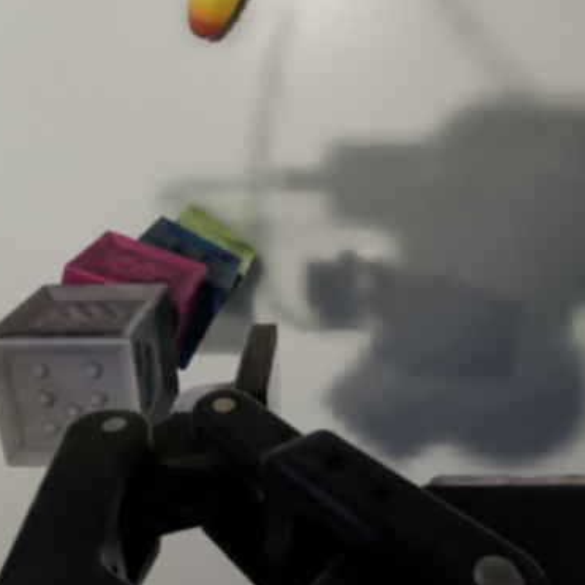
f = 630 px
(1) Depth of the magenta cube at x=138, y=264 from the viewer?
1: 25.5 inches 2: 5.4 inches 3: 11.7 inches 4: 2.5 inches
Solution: 3
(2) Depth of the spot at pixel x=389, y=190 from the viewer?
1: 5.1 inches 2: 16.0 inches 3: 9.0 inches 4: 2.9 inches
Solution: 2
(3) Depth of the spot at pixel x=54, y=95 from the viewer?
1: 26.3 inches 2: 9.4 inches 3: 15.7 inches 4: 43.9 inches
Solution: 3
